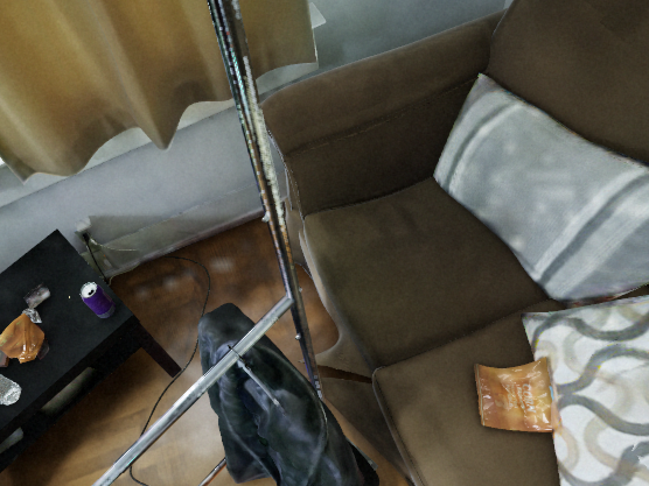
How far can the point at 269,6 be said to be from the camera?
123.9 centimetres

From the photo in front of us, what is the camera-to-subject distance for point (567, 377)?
36.87 inches

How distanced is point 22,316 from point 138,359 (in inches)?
22.91

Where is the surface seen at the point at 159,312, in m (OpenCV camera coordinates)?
(-0.709, 0.301, 1.720)

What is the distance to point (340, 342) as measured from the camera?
1463 mm

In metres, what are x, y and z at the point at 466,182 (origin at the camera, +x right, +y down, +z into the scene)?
(0.354, -0.153, 1.342)

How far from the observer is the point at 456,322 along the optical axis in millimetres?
1151

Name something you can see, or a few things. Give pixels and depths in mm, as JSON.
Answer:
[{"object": "grey striped pillow", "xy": [584, 230], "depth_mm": 1094}, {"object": "orange bag", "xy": [514, 402], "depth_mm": 987}, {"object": "clothes rack", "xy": [227, 16], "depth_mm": 372}]

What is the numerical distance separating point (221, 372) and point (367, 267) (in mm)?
672

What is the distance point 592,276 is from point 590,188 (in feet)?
0.612

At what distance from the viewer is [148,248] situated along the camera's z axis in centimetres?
184.4

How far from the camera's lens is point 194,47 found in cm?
121.1

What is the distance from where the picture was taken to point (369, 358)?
1152 mm

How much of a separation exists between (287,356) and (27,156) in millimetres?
1104

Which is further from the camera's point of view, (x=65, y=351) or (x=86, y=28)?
(x=65, y=351)

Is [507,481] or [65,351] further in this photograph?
[65,351]

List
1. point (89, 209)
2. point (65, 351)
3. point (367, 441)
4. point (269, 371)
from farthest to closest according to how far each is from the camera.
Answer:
1. point (89, 209)
2. point (367, 441)
3. point (65, 351)
4. point (269, 371)

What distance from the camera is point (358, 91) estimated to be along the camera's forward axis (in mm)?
1299
